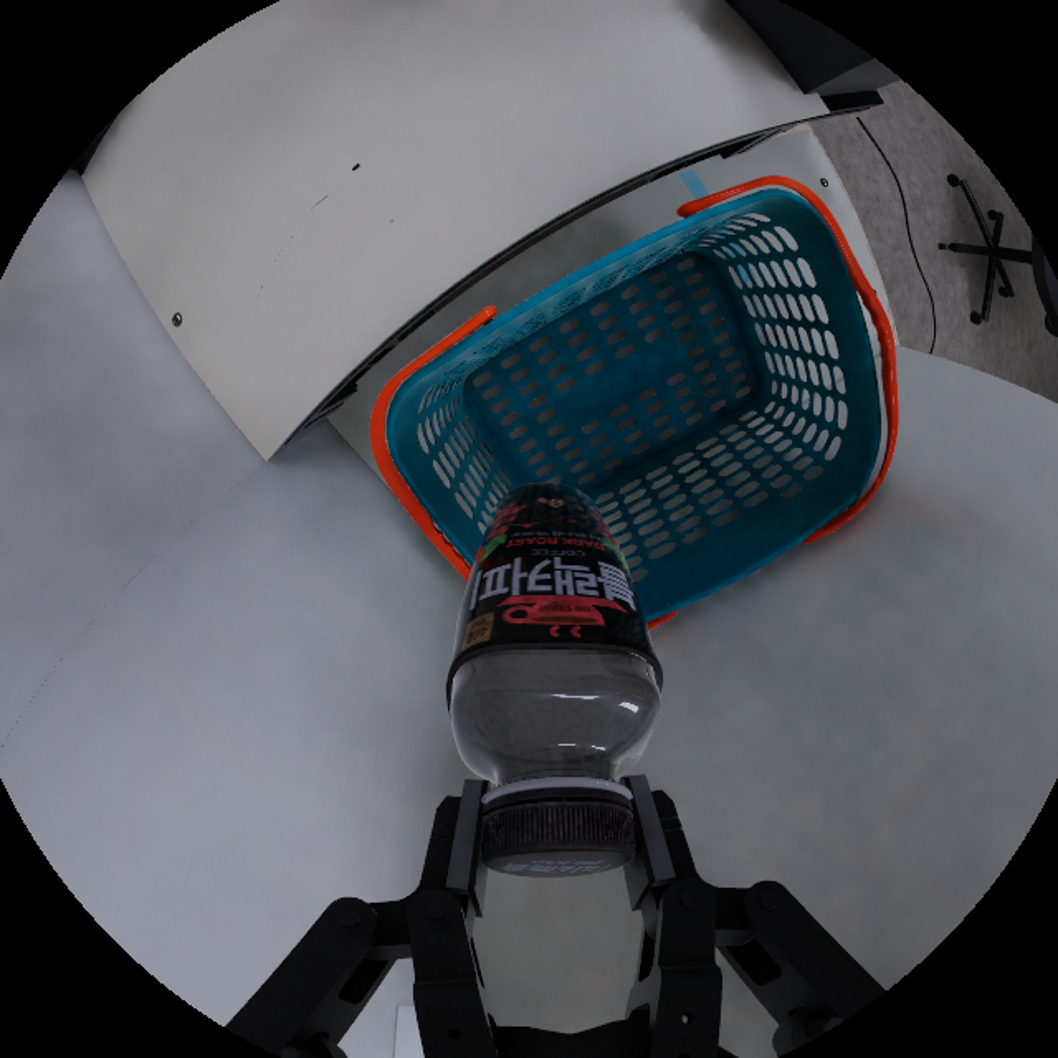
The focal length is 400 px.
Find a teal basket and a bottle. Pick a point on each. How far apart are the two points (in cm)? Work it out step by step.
Teal basket: at (667, 579), depth ≈ 32.8 cm
Bottle: at (582, 691), depth ≈ 9.4 cm
Gap across the image ≈ 10.4 cm
Depth gap = 32.8 - 9.4 = 23.4 cm
Straight-line distance = √(gap across the image² + depth gap²) = √(10.4² + 23.4²) = 25.6 cm
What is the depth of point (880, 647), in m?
0.183
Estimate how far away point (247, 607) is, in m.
0.229
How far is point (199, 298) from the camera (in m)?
0.223
